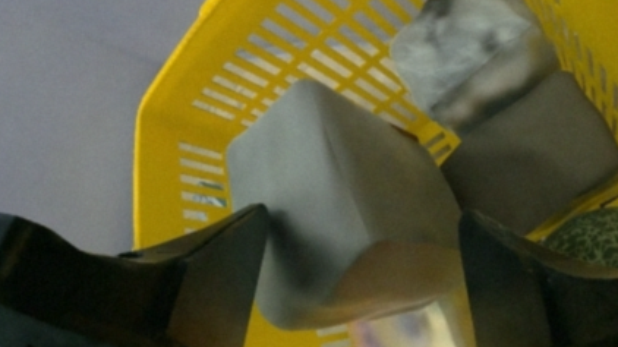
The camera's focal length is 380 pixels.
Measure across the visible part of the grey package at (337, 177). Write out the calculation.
Real size ≈ 11.8 cm
Edge pixels: (314, 80), (373, 320)
Size in pixels = sqrt((373 - 314)^2 + (320 - 80)^2) = 247 px
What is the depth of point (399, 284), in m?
0.160
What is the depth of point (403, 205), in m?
0.158
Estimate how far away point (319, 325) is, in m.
0.154
